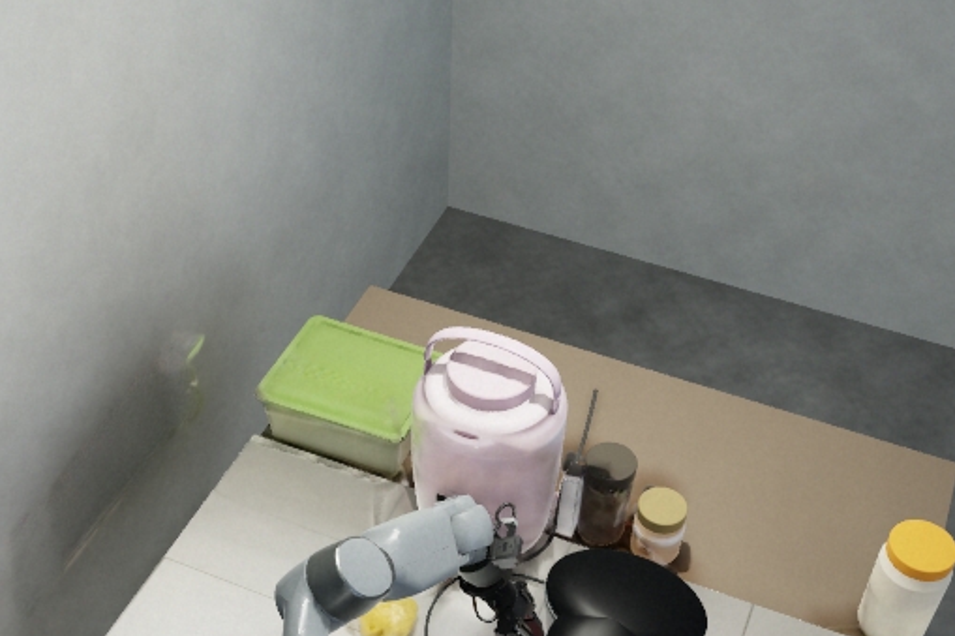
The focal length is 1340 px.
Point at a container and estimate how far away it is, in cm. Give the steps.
Pixel: (348, 449)
Endpoints: (272, 429), (406, 454)
Size in pixels = sqrt((406 - 272)^2 + (454 - 429)^2) = 136 px
Physical size: about 24.9 cm
Depth = focal length * physical size / size in pixels = 1340 * 24.9 / 136 = 245.3 cm
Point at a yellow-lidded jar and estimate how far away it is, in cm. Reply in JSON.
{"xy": [668, 546], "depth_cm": 217.9}
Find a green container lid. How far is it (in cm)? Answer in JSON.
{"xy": [319, 363], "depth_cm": 239.1}
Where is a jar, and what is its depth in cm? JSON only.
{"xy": [892, 595], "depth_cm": 203.0}
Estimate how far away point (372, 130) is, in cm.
348.3
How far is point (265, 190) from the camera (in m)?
3.003
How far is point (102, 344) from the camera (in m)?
2.546
